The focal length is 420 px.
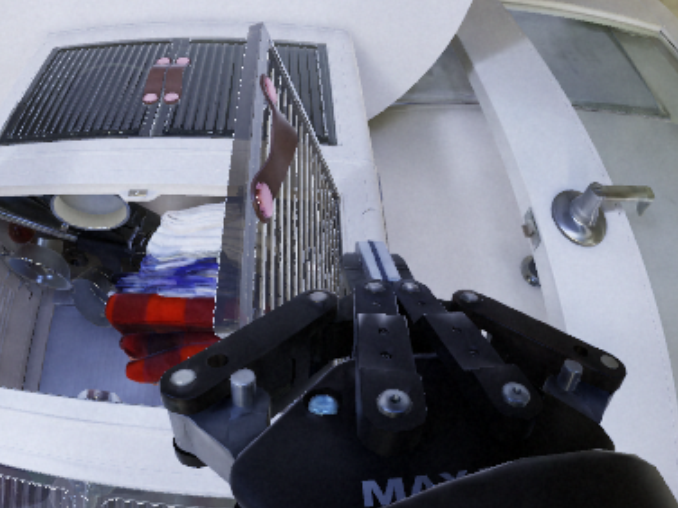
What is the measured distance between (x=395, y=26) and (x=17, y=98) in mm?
528

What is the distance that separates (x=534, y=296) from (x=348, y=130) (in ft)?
1.40

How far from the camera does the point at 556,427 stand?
3.05 inches

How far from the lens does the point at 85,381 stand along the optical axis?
500mm

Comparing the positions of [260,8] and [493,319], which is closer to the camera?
[493,319]

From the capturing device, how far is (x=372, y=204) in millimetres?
394

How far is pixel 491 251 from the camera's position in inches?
27.14

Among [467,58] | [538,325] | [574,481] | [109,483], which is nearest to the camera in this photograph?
[574,481]

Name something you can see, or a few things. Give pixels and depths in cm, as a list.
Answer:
- small colander (42, 260): 41.3 cm
- black utensil (40, 213): 38.7 cm

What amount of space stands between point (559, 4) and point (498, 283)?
816 mm

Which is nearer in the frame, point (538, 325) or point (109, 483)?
point (538, 325)

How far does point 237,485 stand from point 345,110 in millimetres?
443

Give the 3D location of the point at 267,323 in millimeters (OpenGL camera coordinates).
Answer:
(-18, -18, -105)

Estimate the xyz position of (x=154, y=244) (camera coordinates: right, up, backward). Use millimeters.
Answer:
(-197, 13, -416)

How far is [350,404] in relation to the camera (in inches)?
3.19

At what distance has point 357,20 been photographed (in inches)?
21.34

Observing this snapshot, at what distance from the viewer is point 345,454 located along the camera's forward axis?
0.07 m

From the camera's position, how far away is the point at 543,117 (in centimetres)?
63.5
